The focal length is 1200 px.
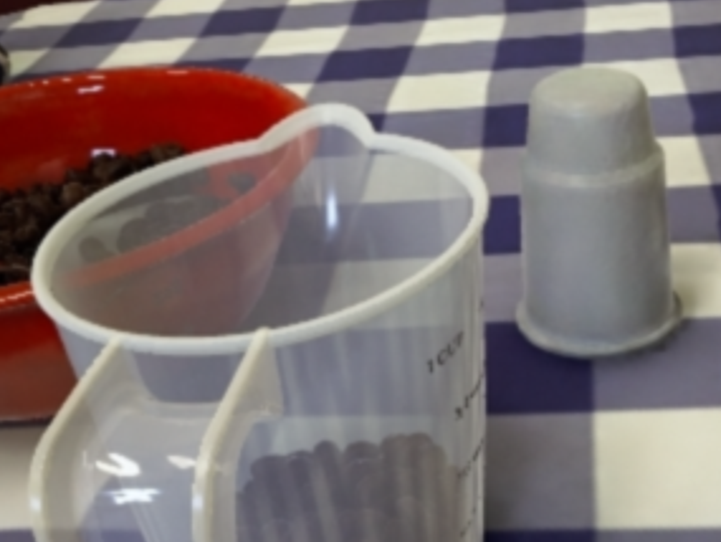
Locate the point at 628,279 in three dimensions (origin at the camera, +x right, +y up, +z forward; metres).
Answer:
(0.070, -0.002, 0.309)

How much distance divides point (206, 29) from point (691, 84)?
277 mm

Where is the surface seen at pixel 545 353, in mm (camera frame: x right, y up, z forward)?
(51, -22, 326)

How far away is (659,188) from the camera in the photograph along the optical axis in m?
0.305

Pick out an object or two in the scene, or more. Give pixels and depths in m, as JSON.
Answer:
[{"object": "clear cup", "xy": [213, 472], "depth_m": 0.162}, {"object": "white cup", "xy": [583, 160], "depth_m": 0.297}]

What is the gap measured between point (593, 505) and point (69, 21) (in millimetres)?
520

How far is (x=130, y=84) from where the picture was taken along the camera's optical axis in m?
0.409

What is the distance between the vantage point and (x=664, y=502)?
26.5 cm

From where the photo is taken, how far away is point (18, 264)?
0.365m

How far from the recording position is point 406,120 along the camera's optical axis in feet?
1.619

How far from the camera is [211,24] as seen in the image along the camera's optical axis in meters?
0.657

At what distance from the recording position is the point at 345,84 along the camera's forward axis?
54.2 cm

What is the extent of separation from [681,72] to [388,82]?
0.128 metres

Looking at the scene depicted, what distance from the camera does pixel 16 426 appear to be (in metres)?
0.332
